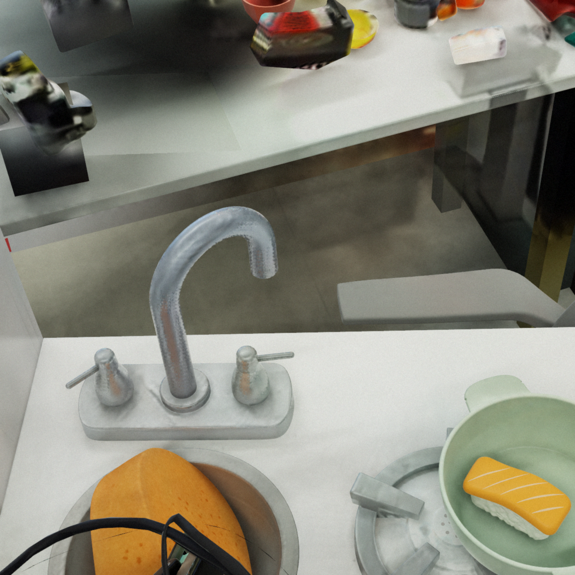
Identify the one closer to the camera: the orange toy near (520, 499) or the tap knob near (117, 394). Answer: Between the orange toy near (520, 499) and the tap knob near (117, 394), the one that comes first in depth is the orange toy.
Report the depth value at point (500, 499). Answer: The camera is separated from point (500, 499) by 59.2 centimeters.
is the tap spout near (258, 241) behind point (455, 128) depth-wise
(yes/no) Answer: no
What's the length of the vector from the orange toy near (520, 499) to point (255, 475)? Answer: Between the orange toy near (520, 499) and point (255, 475), the distance is 18.8 centimeters.
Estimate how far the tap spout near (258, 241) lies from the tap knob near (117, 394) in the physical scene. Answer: The Euclidean distance from the tap knob near (117, 394) to the tap spout near (258, 241) measures 15.2 centimeters.
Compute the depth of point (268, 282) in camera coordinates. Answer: In camera coordinates, point (268, 282) has a depth of 196.2 centimeters.
